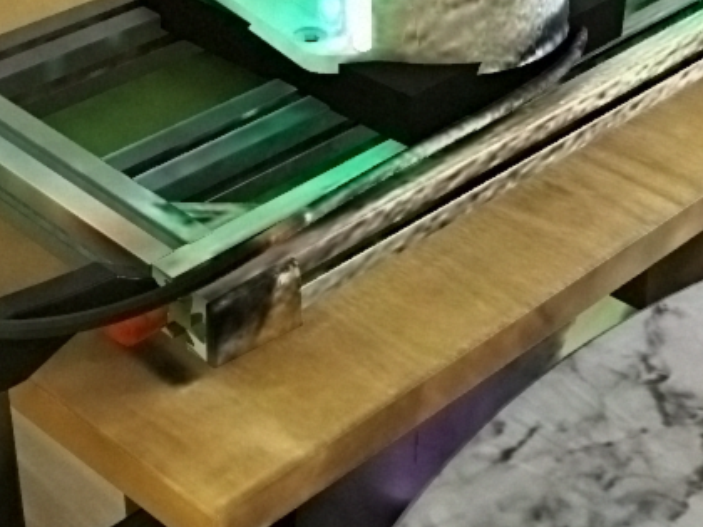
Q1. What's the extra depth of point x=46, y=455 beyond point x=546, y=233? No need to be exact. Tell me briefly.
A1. The gap is 103 centimetres.

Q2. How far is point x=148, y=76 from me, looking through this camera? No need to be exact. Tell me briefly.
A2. Looks like 90 centimetres.

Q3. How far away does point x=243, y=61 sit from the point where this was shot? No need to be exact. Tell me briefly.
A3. Somewhere near 85 centimetres.

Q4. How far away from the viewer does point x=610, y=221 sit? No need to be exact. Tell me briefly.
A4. I'd say 81 centimetres.

